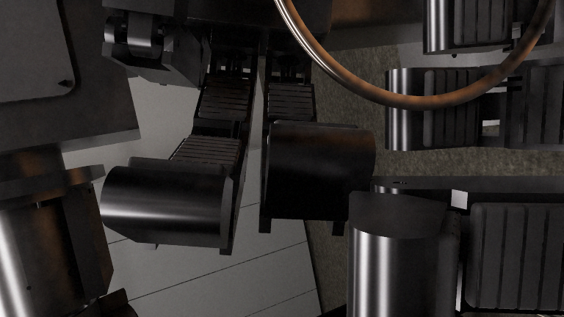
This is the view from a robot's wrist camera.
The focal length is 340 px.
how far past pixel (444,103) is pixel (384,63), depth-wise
56.8 inches.

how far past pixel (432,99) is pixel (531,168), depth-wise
37.5 inches.

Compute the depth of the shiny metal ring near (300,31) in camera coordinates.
3.1 inches.

